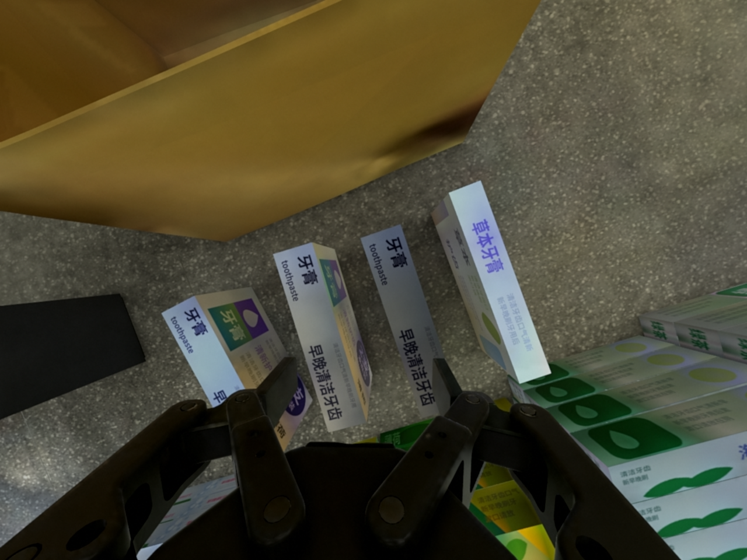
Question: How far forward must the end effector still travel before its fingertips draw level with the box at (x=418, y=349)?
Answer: 13.2 cm.

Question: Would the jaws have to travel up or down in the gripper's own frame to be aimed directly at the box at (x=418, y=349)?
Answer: Down.

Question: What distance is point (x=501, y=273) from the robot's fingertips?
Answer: 21.8 cm.

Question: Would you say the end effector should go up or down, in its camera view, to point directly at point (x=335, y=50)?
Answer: Up.

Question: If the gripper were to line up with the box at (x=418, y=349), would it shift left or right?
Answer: Right.

